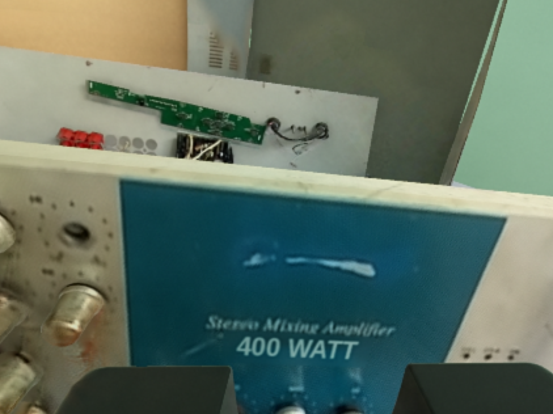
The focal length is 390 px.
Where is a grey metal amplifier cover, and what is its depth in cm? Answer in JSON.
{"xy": [302, 3], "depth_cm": 59.9}
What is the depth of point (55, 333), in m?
0.12
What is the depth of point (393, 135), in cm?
55.8
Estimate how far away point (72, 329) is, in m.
0.12
